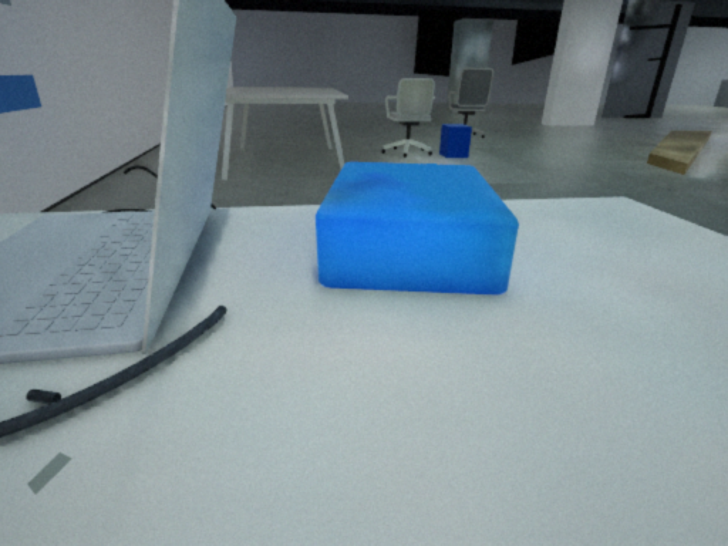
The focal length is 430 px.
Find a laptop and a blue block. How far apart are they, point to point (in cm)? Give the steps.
Laptop: pixel (135, 270), depth ≈ 45.5 cm
Blue block: pixel (384, 245), depth ≈ 42.4 cm
Offset across the image ≈ 26.1 cm
Depth offset = 45.5 - 42.4 = 3.1 cm
Distance = √(offset across the image² + depth offset²) = √(26.1² + 3.1²) = 26.3 cm
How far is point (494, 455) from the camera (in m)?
0.256
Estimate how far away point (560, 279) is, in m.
0.478
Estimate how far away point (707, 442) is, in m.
0.268
